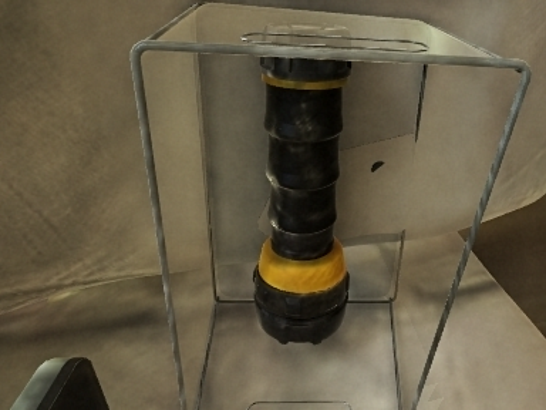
How far does the TCP still need to travel forward to reach the level of the point at (168, 284)?
(1) 15.9 cm
(2) 27.2 cm
(3) 9.3 cm
(4) 46.5 cm
-> 3
How far left or right should I steer the arm to line up with the point at (303, 237)?
(1) left: 2.2 cm
(2) right: 2.2 cm
-> 1
Horizontal alignment with the point at (168, 284) requires moving which way, left or right?
(1) right
(2) left
-> 2
What side-to-side motion aligns the claw with the point at (334, 140)?
-> Left: 0.3 cm.
